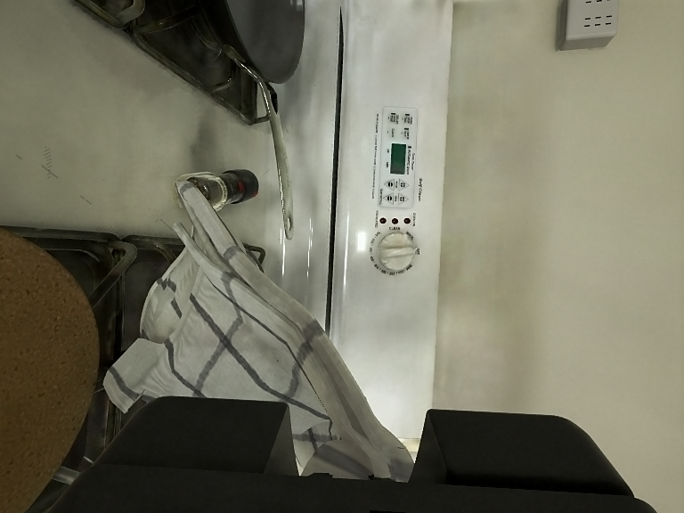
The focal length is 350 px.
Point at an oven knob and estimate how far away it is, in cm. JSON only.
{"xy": [399, 248], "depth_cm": 48.2}
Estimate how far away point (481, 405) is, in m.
0.699
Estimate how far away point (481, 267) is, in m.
0.695
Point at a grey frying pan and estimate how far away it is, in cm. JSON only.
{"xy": [253, 28], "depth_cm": 41.3}
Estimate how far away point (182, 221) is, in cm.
37.9
